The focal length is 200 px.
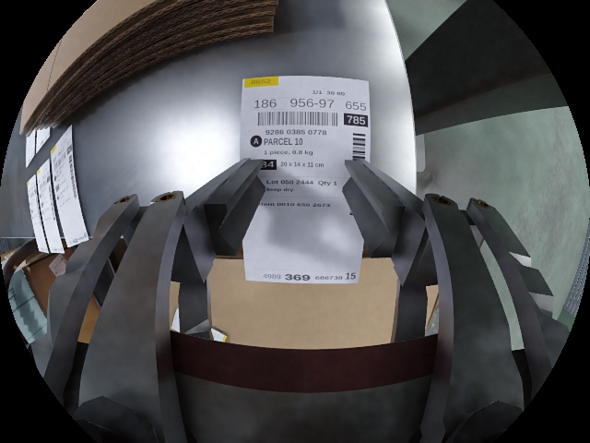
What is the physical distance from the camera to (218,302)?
370 millimetres

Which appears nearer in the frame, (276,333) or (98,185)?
(98,185)

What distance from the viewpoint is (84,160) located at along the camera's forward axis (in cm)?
12.0

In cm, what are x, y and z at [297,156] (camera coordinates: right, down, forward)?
(0.1, -3.7, 11.3)

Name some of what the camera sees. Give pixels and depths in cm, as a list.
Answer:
- flat brown mailer box [183,19]: 6.6 cm

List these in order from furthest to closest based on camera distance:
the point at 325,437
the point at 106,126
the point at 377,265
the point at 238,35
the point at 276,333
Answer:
1. the point at 276,333
2. the point at 377,265
3. the point at 106,126
4. the point at 238,35
5. the point at 325,437

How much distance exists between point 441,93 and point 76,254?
447 mm

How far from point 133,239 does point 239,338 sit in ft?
1.515

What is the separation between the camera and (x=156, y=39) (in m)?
0.073

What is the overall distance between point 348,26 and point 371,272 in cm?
34.9

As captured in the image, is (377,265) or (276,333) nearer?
(377,265)

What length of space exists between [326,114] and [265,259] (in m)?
0.097

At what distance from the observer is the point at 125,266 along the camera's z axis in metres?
0.023

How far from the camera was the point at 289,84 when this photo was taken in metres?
0.102

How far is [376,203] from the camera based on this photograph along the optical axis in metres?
0.060

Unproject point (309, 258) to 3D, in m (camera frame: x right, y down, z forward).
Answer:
(0.009, 0.024, 0.128)

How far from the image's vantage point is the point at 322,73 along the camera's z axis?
10.2 centimetres

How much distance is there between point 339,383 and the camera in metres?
0.015
